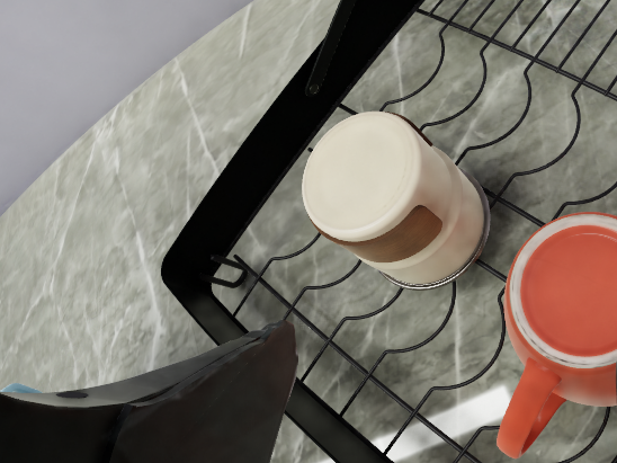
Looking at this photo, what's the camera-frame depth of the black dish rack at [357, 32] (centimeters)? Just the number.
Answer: 36.6
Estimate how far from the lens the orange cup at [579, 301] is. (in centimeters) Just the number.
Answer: 17.8
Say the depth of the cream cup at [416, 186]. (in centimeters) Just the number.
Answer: 24.6
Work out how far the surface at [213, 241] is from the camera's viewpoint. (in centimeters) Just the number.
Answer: 38.8
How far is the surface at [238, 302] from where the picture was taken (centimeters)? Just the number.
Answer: 42.2
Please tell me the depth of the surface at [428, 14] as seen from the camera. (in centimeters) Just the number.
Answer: 37.7
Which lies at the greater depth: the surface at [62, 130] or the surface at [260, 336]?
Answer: surface at [62, 130]
